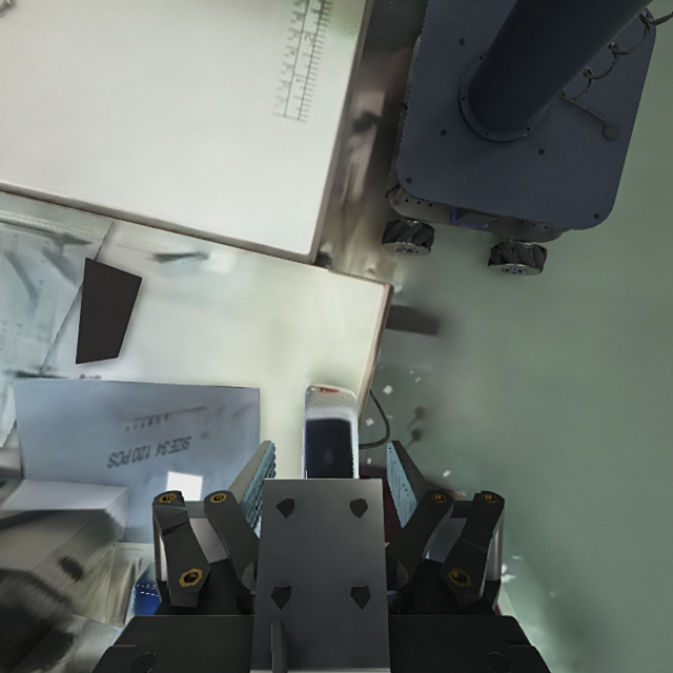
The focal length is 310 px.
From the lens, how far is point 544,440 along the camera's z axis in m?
1.014

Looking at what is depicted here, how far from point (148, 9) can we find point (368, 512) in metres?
0.296

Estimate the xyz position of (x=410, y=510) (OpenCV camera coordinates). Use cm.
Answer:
(3.2, 7.5, 13.5)

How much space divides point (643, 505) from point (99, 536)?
1.487m

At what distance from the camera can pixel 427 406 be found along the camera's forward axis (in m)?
1.005

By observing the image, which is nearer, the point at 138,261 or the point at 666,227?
the point at 138,261

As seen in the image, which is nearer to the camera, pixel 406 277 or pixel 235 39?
pixel 235 39

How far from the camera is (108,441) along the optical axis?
231 millimetres

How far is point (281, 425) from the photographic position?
0.233 metres

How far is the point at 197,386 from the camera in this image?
228 mm

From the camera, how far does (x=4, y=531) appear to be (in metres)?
0.183

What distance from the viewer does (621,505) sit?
1032mm

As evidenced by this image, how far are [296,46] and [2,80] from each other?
184 mm

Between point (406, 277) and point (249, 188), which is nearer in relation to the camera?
point (249, 188)

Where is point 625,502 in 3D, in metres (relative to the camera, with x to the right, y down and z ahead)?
(0.947, 0.544, 1.031)

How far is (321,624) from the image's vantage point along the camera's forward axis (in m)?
0.063

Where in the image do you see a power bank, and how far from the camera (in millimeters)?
[326,423], 213 millimeters

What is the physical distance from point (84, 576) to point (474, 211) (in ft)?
2.803

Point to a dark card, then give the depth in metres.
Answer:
(118, 297), 0.222 metres
